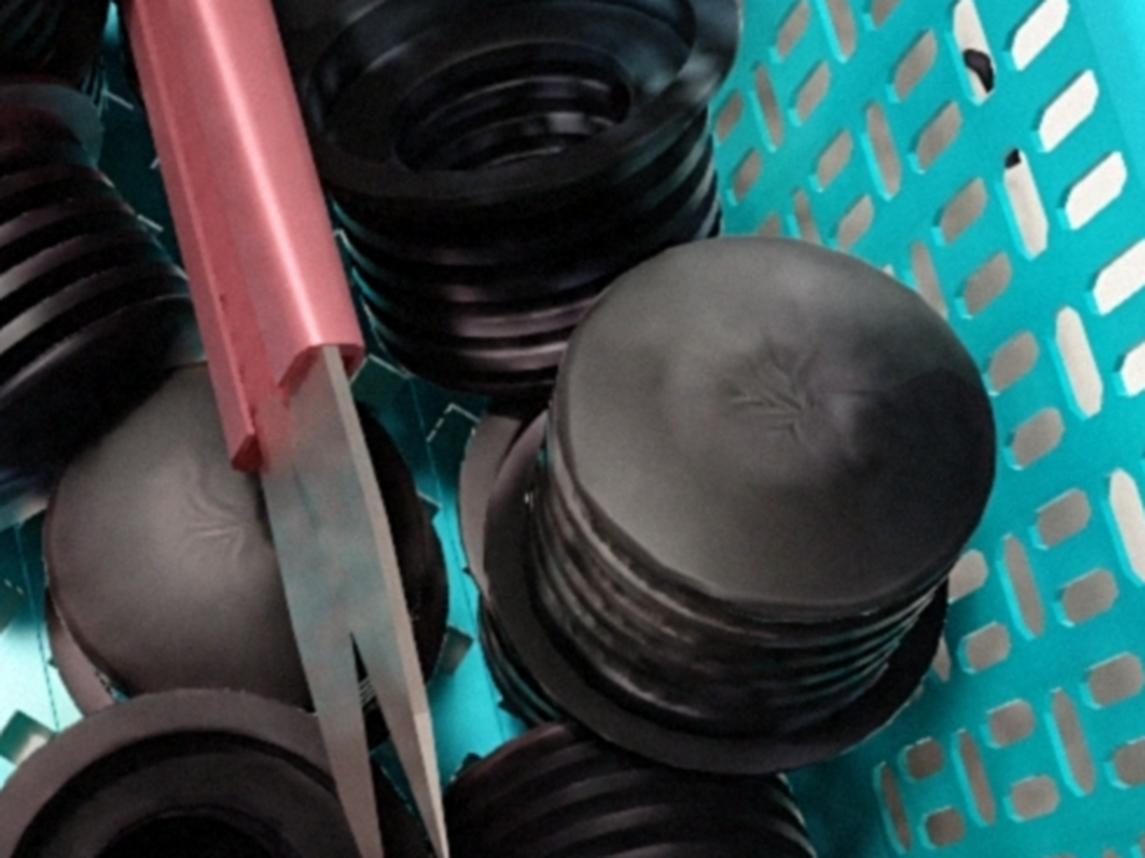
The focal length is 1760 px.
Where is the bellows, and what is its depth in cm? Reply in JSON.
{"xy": [683, 466], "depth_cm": 12.0}
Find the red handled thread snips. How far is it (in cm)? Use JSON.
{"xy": [223, 92], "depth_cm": 13.0}
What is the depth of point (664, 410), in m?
0.12
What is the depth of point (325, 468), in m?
0.12
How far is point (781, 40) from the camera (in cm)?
18.9
